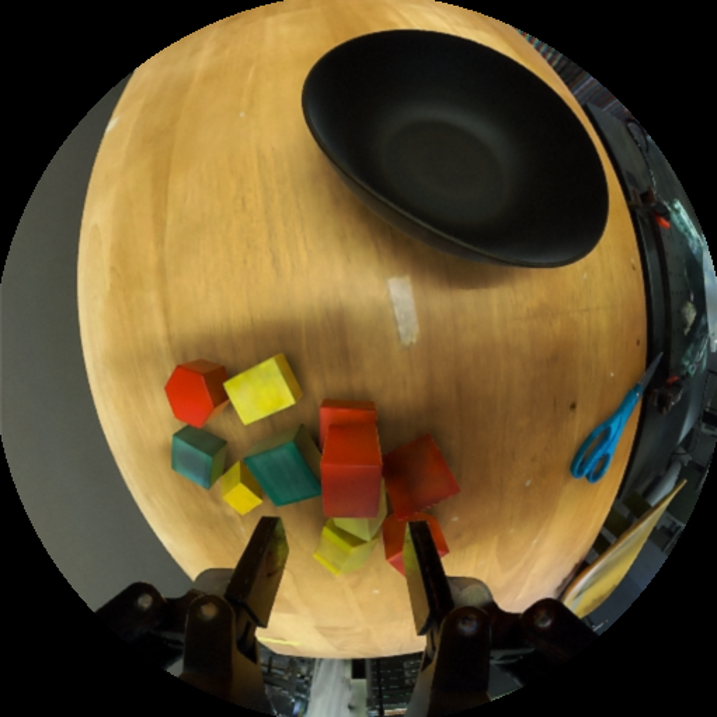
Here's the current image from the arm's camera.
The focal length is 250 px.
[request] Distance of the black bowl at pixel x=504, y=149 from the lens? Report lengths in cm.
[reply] It's roughly 12 centimeters from the lens.
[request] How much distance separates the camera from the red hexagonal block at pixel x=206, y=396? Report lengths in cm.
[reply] The camera is 12 centimeters from the red hexagonal block at pixel x=206, y=396.
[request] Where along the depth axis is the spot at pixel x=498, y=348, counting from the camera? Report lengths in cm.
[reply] Maybe 15 centimeters.
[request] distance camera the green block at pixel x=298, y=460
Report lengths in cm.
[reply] Maybe 13 centimeters.
